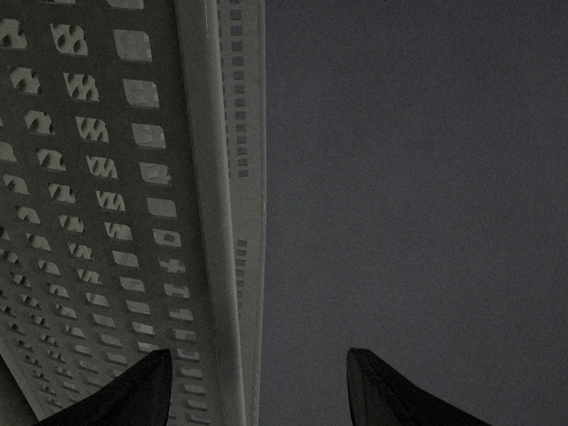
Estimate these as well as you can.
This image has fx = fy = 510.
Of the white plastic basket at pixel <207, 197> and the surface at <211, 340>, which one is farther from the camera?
surface at <211, 340>
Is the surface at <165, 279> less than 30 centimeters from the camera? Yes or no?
Yes
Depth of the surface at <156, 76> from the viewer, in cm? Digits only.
10.6
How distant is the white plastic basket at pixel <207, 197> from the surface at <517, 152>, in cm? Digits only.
53.2
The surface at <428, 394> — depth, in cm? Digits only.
10.0
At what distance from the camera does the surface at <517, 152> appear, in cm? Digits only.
56.1
